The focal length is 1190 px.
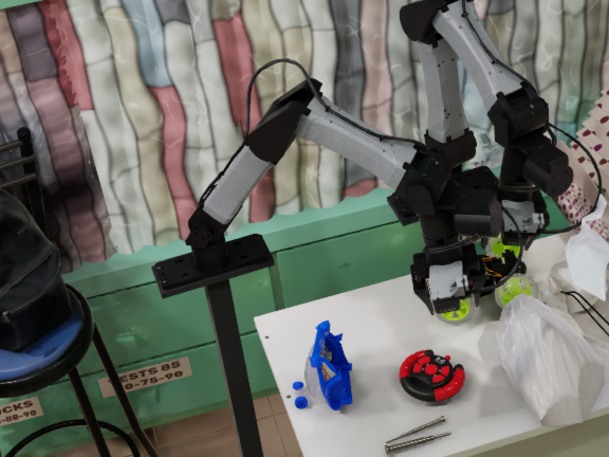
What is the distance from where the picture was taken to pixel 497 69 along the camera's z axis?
1.886 metres

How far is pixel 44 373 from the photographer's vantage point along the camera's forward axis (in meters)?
2.369

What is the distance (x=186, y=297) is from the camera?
2.898m

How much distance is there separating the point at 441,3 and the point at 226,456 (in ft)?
5.077

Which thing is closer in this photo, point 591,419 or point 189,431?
point 591,419

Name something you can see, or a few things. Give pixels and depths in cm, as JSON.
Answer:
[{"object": "blue shell", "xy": [334, 388], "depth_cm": 181.1}, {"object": "white plastic bag", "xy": [570, 392], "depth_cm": 176.7}]

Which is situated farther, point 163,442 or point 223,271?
point 163,442

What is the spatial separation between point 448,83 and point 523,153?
220 millimetres

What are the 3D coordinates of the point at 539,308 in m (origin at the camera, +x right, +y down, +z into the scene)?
(0.367, 0.125, 1.842)

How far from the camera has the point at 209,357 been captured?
304.1 cm

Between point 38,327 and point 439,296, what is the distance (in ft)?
3.058

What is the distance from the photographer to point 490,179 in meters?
2.233

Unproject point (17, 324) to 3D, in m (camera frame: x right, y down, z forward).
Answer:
(-0.564, 0.188, 2.348)

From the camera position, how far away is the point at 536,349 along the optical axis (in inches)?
70.97

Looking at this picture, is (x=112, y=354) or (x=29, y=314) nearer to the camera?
(x=29, y=314)

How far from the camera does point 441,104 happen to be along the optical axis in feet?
6.768

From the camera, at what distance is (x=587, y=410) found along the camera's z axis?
179.0cm

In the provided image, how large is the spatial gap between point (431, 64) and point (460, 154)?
186mm
